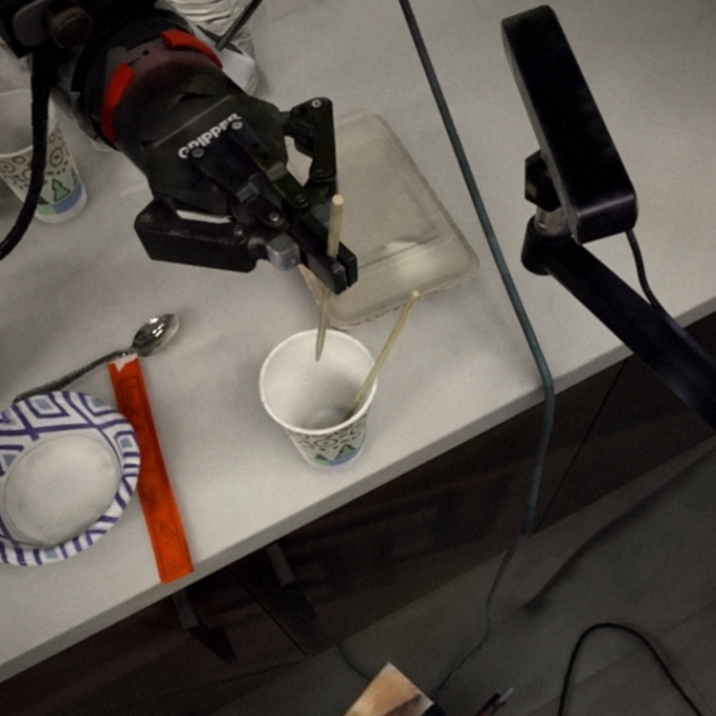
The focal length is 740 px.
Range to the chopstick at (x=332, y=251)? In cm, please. ~35.4 centimeters
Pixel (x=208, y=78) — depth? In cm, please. ~39.1 centimeters
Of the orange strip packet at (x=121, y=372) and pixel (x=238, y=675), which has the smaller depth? The orange strip packet at (x=121, y=372)
